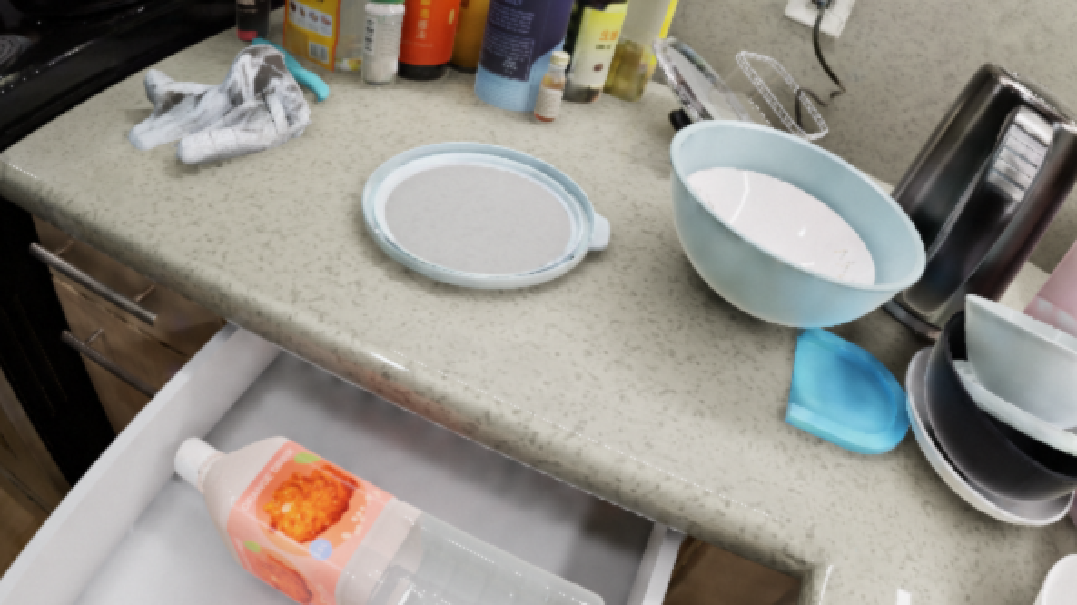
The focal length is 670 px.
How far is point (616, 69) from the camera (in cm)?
71.4
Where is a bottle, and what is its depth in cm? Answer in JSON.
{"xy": [451, 587], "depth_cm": 36.2}
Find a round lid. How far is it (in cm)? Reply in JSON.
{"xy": [493, 208], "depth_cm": 52.8}
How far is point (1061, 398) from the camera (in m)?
0.382
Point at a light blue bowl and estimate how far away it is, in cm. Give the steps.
Pixel: (743, 267)
Edges: (670, 161), (894, 296)
Size in pixels = √((894 − 670)² + (296 − 161)²) = 262 px
True size ≈ 18.3 cm
Distance = focal length × true size ÷ size in pixels = 670 × 18.3 ÷ 262 = 46.8 cm
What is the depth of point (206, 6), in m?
0.611
